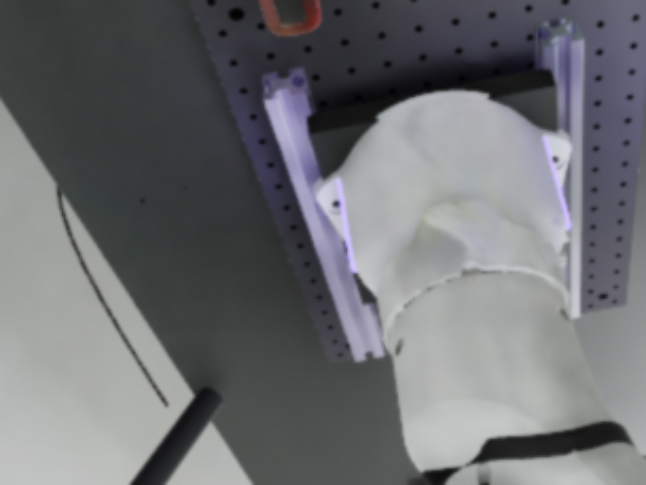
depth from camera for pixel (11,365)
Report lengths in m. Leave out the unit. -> 1.138
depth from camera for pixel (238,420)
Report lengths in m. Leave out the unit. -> 0.988
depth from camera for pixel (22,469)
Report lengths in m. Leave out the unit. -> 1.102
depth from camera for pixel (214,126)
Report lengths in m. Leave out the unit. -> 0.650
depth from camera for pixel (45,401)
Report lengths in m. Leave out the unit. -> 1.178
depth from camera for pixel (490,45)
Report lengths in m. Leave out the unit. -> 0.589
